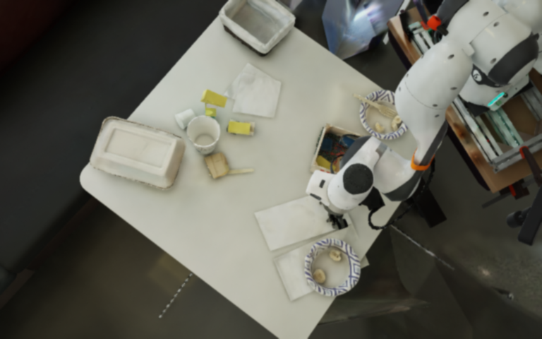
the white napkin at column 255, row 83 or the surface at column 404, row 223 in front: the white napkin at column 255, row 83
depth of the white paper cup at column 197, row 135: 171 cm
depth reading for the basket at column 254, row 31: 181 cm
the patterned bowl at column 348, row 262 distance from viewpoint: 165 cm
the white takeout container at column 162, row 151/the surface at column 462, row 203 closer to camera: the white takeout container at column 162, row 151
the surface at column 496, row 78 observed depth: 117 cm
